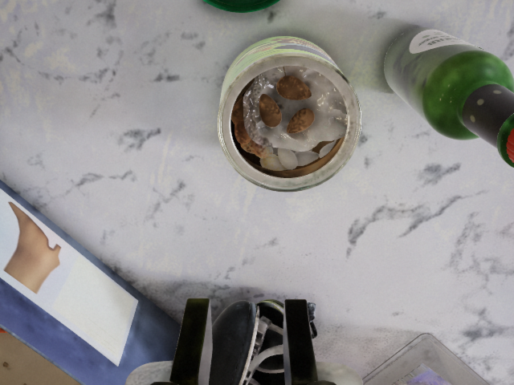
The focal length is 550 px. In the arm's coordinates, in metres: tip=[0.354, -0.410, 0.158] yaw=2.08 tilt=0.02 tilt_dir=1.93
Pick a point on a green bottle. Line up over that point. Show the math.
Green bottle: at (450, 96)
Spot straight below the gripper: (245, 134)
Gap right in the image ~ 0.104 m
Gap up in the image ~ 0.041 m
Image right, in the arm's axes = (cos(yaw), sin(yaw)) = (cos(2.08), sin(2.08)) = (-0.487, 0.873)
Image up, in the arm's axes = (-sin(yaw), cos(yaw)) = (-0.873, -0.487)
Move = gap right * image right + gap up * image up = 0.104 * (-0.487, 0.873) + 0.041 * (-0.873, -0.487) = (-0.086, 0.071) m
Goal = tip + move = (0.354, -0.410) + (-0.086, 0.071) = (0.268, -0.339) m
Length of the move = sqrt((-0.086)**2 + 0.071**2) = 0.112 m
Already lined up (within 0.02 m)? 0.112 >= 0.02, so no
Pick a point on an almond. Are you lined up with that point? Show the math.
Almond: at (290, 88)
Spot straight below the gripper: (245, 134)
Gap right in the image ~ 0.028 m
Gap up in the image ~ 0.031 m
Image right, in the arm's axes = (cos(yaw), sin(yaw)) = (cos(2.08), sin(2.08)) = (-0.487, 0.873)
Image up, in the arm's axes = (-sin(yaw), cos(yaw)) = (-0.873, -0.487)
Move = gap right * image right + gap up * image up = 0.028 * (-0.487, 0.873) + 0.031 * (-0.873, -0.487) = (-0.041, 0.009) m
Goal = tip + move = (0.354, -0.410) + (-0.041, 0.009) = (0.313, -0.401) m
Length of the move = sqrt((-0.041)**2 + 0.009**2) = 0.042 m
Lined up (within 0.02 m)? 0.042 >= 0.02, so no
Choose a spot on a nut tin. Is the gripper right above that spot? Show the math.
Nut tin: at (238, 111)
Spot straight below the gripper: (245, 134)
Gap right in the image ~ -0.004 m
Gap up in the image ~ 0.016 m
Image right, in the arm's axes = (cos(yaw), sin(yaw)) = (cos(2.08), sin(2.08)) = (-0.487, 0.873)
Image up, in the arm's axes = (-sin(yaw), cos(yaw)) = (-0.873, -0.487)
Move = gap right * image right + gap up * image up = -0.004 * (-0.487, 0.873) + 0.016 * (-0.873, -0.487) = (-0.012, -0.011) m
Goal = tip + move = (0.354, -0.410) + (-0.012, -0.011) = (0.342, -0.421) m
Length of the move = sqrt((-0.012)**2 + (-0.011)**2) = 0.016 m
Lined up (within 0.02 m)? 0.016 < 0.02, so yes
